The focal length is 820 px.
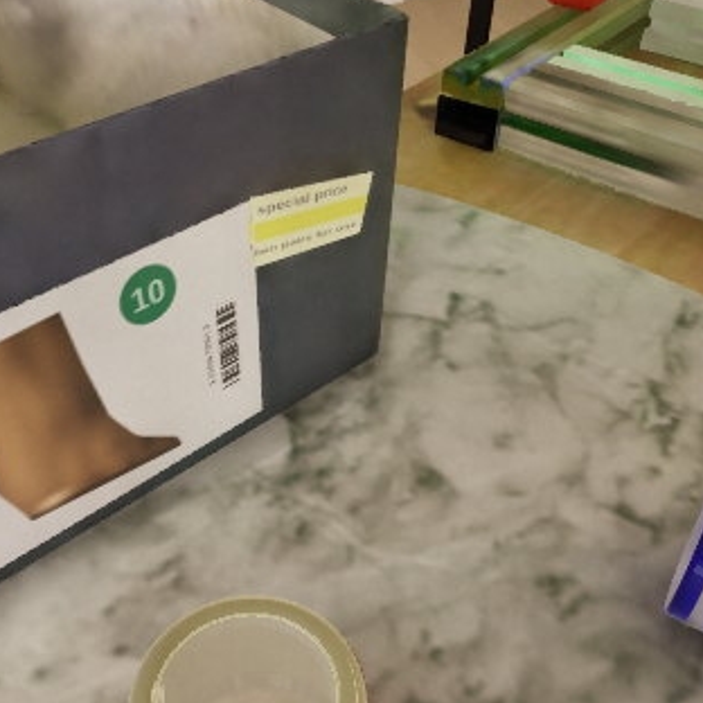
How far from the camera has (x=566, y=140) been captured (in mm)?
448

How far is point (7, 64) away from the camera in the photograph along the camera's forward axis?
0.43 meters

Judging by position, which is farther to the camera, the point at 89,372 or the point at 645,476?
the point at 645,476

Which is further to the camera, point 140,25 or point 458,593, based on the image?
point 140,25

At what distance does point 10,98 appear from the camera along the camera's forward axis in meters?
0.44

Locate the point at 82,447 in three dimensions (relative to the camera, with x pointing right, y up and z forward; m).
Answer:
(-0.071, -0.025, 0.211)

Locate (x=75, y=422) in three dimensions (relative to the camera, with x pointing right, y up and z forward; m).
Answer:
(-0.070, -0.018, 0.204)

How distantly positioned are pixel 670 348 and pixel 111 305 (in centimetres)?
20.4

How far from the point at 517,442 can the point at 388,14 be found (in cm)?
13.2

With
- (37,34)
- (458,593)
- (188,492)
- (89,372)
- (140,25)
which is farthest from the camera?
(37,34)

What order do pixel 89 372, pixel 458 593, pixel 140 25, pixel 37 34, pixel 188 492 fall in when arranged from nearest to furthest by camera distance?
1. pixel 89 372
2. pixel 458 593
3. pixel 188 492
4. pixel 140 25
5. pixel 37 34

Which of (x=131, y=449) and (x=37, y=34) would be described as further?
(x=37, y=34)

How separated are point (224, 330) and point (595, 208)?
0.26 meters

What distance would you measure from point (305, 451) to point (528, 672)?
94 millimetres

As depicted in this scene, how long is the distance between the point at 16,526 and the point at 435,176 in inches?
12.02

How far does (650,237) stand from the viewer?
16.08 inches

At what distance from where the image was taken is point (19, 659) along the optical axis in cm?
20.1

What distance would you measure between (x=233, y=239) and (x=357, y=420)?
8.4 cm

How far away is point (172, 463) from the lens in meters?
0.24

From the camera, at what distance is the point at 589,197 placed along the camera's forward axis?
435mm

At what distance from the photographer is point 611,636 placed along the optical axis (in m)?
0.21

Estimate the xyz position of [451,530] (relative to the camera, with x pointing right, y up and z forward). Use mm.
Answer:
(29, -53, 238)

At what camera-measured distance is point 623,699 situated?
0.20m
